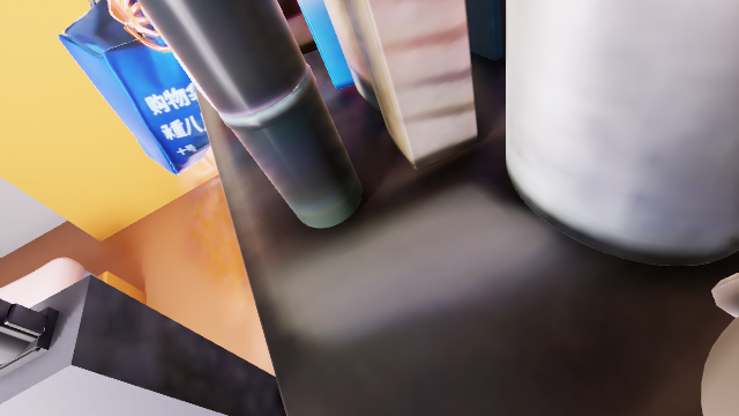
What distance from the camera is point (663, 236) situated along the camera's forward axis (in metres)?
0.051

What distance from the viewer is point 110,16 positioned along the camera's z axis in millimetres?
524

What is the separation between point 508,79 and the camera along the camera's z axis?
6.0 centimetres

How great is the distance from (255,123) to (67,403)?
57.7cm

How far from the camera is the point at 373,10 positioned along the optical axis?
0.060m

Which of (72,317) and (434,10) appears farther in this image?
(72,317)

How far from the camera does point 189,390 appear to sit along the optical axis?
55.6 cm

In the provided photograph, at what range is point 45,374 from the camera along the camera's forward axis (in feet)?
1.299

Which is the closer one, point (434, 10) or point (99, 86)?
point (434, 10)

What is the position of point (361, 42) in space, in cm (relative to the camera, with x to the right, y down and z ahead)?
(-0.2, -3.6, 7.5)

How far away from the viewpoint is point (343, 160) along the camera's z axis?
0.254ft

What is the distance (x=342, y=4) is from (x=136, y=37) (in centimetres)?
56.3

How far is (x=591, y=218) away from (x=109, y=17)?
27.55 inches

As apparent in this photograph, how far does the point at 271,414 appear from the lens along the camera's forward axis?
759 millimetres

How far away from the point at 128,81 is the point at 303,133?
1.916ft

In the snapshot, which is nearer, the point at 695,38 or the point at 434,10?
the point at 695,38

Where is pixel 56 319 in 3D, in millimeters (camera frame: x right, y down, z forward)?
(-409, 145, 449)
